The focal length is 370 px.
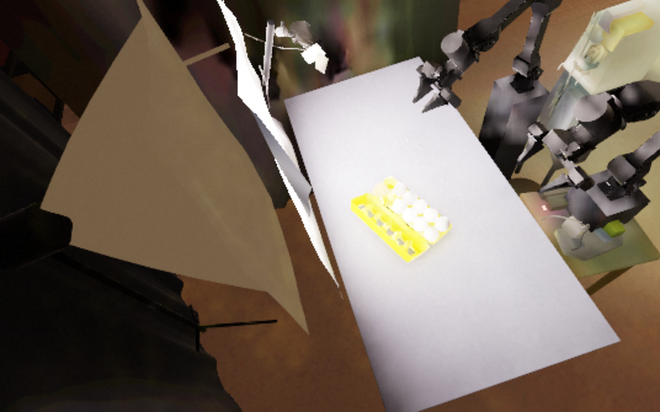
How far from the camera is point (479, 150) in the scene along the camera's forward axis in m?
1.249

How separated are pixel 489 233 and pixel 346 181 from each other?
1.577 feet

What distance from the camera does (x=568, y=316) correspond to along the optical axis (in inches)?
37.32

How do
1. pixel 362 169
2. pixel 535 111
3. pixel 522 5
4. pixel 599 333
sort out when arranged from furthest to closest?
pixel 535 111 > pixel 362 169 > pixel 522 5 > pixel 599 333

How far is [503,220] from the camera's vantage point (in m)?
1.107

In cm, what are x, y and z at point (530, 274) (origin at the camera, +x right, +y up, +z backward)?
(55.1, -19.0, -101.5)

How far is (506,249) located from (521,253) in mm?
40

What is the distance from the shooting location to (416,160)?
1.267 metres

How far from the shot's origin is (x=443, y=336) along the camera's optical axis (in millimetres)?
970

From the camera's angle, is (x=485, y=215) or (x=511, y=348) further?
(x=485, y=215)

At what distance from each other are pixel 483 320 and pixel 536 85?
923 millimetres

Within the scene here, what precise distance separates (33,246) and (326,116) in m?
0.995

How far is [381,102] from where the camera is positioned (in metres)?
1.433

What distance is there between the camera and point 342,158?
4.335ft

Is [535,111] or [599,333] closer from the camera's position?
[599,333]

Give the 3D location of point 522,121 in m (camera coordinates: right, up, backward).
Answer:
(0.756, 0.334, -1.433)

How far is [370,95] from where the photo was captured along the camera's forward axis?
1.463 m

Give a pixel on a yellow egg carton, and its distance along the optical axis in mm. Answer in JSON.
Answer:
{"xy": [403, 229], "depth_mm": 1128}
